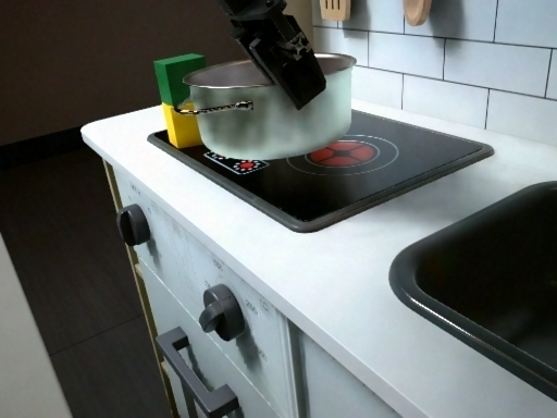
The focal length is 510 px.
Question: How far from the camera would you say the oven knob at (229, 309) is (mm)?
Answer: 340

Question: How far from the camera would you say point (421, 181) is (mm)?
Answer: 359

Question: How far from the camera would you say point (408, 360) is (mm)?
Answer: 212

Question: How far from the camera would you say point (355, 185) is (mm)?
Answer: 361

